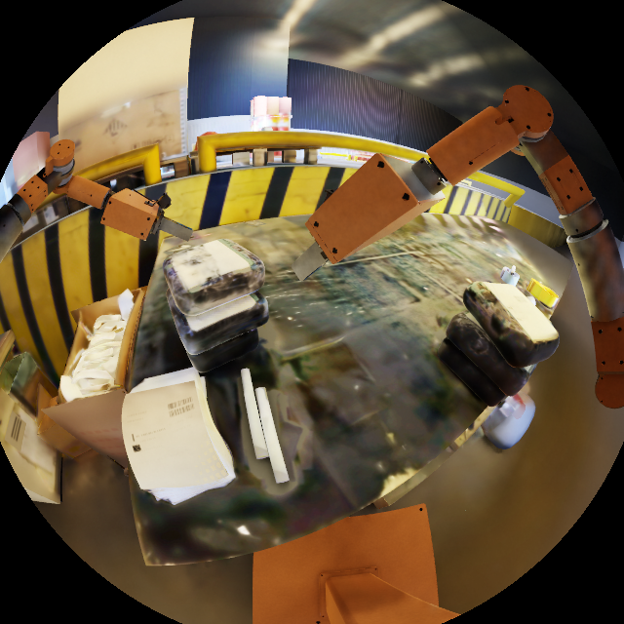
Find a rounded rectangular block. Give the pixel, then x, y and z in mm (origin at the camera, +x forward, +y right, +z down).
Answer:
(520, 331), at (236, 296, 28)

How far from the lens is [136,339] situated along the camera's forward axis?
40.9 centimetres

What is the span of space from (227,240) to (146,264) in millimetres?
838

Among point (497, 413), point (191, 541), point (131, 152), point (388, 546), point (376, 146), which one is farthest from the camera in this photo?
point (376, 146)

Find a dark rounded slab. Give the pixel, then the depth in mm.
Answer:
(483, 392), 310 mm

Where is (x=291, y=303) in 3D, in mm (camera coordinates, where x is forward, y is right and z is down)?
(531, -48, -19)

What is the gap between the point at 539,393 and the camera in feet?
3.494

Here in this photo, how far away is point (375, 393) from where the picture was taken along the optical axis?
1.144ft

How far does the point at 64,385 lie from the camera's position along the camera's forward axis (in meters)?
0.276

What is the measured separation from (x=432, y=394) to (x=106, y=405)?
0.612 m

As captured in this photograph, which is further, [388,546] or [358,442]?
[388,546]

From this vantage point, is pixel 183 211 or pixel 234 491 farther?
pixel 183 211

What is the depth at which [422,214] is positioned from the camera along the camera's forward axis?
1448 millimetres

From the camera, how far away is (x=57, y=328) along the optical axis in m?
0.767

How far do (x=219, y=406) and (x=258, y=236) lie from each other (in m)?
0.724

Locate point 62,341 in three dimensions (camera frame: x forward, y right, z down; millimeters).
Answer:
(821, -1519, 181)

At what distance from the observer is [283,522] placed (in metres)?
0.193

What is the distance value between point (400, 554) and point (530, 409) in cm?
114.1

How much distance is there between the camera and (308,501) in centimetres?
21.6
